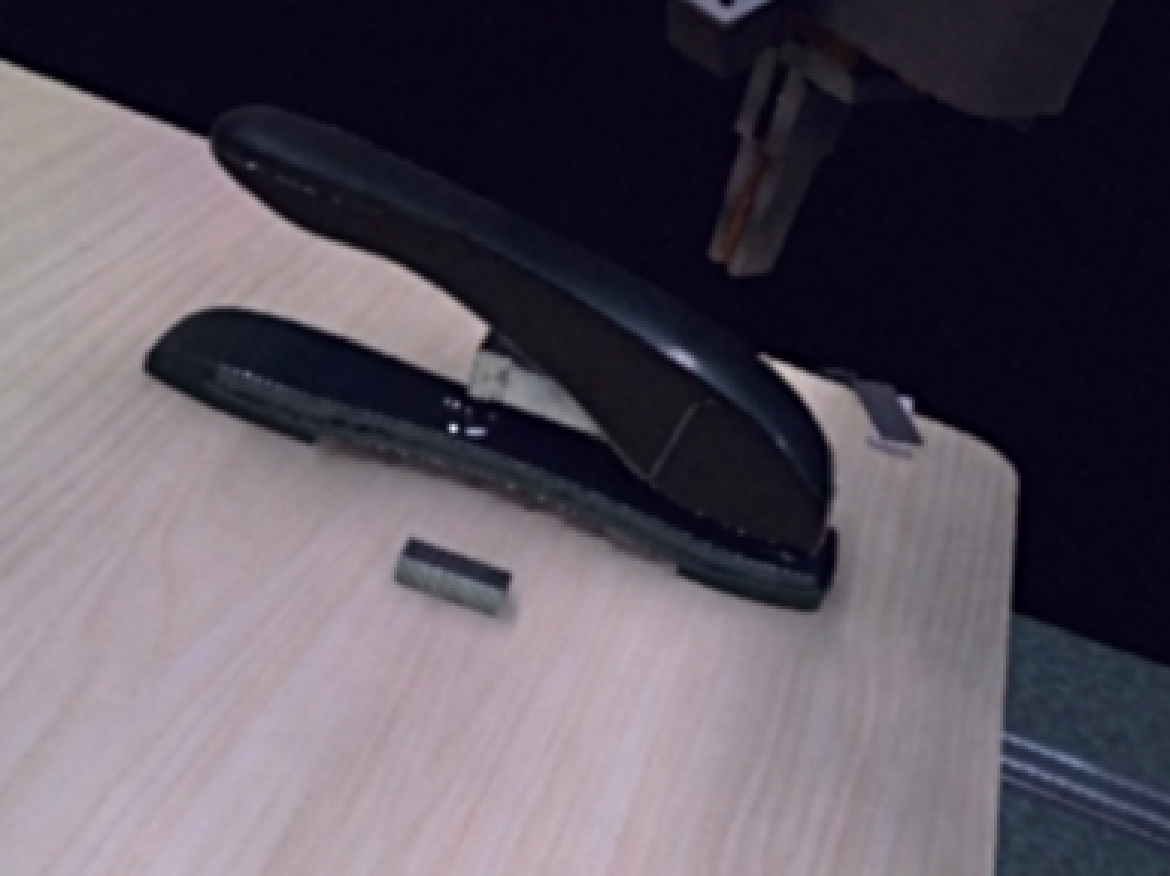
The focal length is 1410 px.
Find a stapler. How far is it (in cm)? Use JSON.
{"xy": [659, 434], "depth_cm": 45.3}
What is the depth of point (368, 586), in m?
0.429
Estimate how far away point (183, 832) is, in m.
0.343
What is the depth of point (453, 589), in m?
0.430
